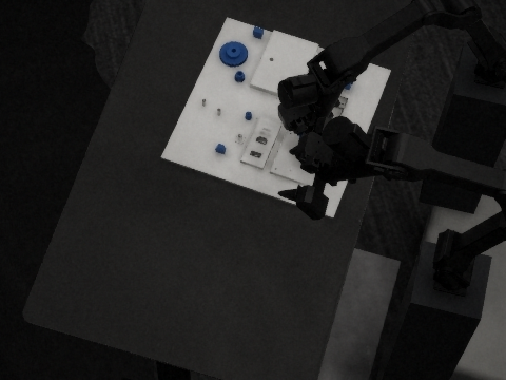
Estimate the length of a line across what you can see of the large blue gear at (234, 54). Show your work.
Real span ~ 6.2 cm
Edges: (219, 54), (247, 54)
Span in pixels = 247 - 219 = 28 px
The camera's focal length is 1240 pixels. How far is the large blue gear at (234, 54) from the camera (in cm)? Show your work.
Depth = focal length * real span / span in pixels = 1240 * 6.2 / 28 = 274.6 cm
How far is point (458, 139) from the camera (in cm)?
283.5
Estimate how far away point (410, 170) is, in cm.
209.0
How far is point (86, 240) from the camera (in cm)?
254.7
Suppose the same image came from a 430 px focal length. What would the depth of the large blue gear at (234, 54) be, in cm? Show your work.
Depth = focal length * real span / span in pixels = 430 * 6.2 / 28 = 95.2 cm
